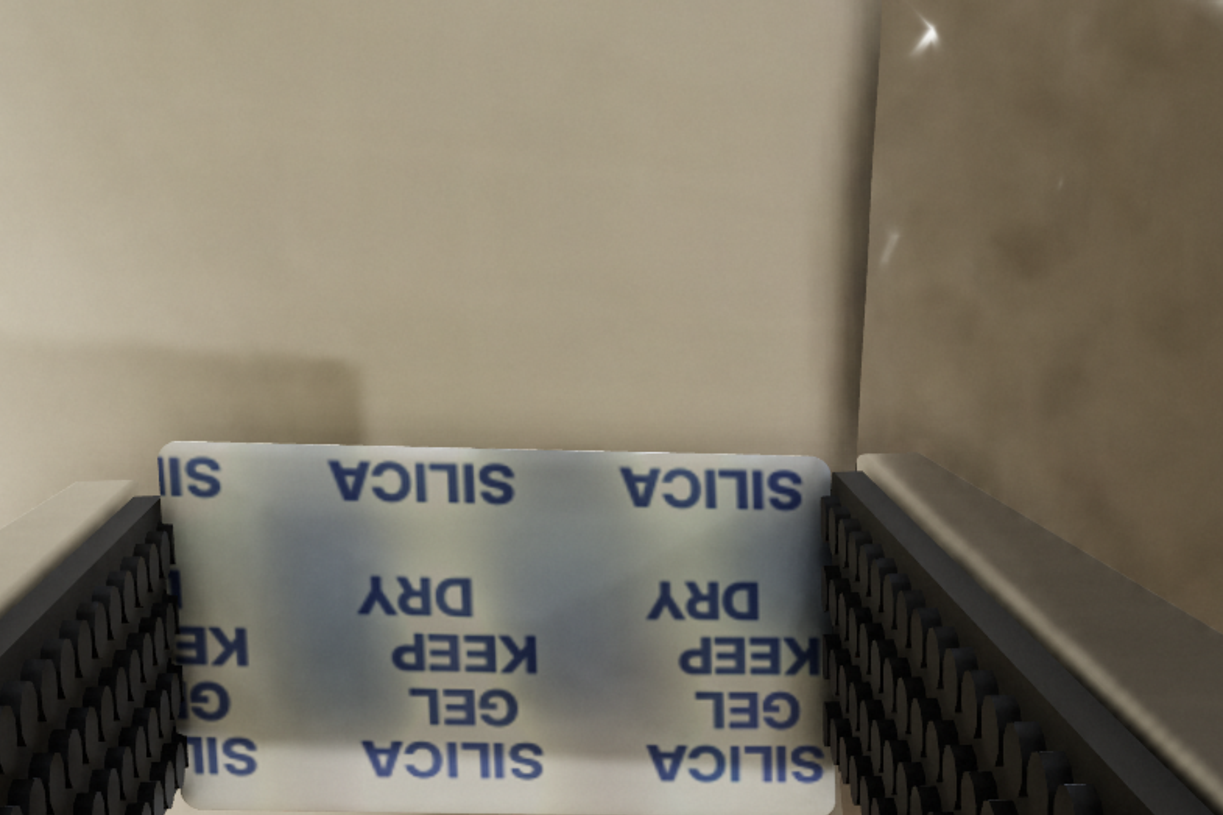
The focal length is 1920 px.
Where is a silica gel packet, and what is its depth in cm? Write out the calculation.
Location: (641, 606)
Edge pixels: (493, 813), (498, 448)
Size in pixels = √((498 - 493)² + (813 - 448)²) = 365 px
Actual size ≈ 2.5 cm
Depth = focal length × actual size / size in pixels = 1920 × 2.5 / 365 = 13.2 cm
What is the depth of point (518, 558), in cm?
12.9
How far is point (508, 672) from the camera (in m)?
0.130
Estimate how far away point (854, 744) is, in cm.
12.3
